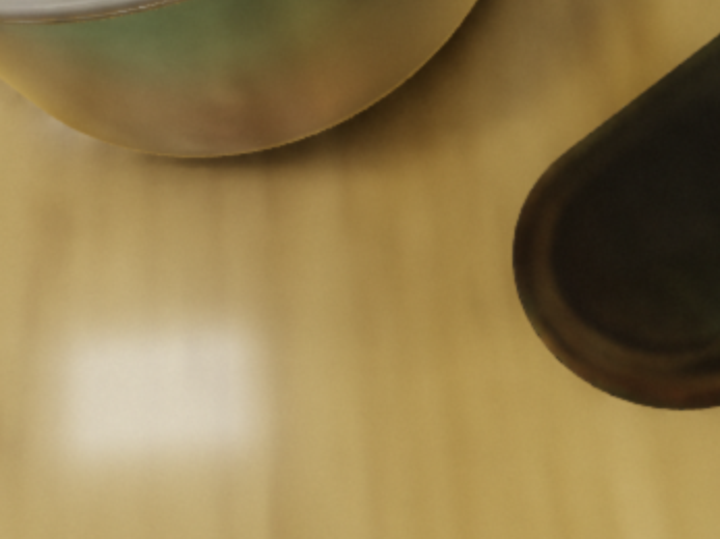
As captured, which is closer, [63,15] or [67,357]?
[63,15]

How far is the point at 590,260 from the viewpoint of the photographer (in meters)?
0.110

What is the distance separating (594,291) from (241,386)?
0.204ft

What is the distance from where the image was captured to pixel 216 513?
0.108 meters

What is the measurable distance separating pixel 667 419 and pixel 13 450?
0.372 ft

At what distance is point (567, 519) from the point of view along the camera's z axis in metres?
0.103

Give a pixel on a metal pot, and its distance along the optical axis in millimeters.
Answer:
[258, 88], 92 millimeters

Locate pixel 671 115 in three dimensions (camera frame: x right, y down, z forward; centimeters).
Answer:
(5.3, -2.7, 11.4)

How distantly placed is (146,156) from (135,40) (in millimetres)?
49

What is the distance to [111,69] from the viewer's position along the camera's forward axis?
8.2 cm

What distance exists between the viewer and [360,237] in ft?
0.378

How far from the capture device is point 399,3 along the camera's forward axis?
8.9cm

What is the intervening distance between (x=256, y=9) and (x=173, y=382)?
6.8 cm

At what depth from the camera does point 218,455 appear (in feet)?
0.359

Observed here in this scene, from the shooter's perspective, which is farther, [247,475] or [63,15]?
[247,475]

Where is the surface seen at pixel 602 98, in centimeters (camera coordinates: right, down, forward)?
(4.3, -3.1, 11.7)

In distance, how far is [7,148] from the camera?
0.410 feet
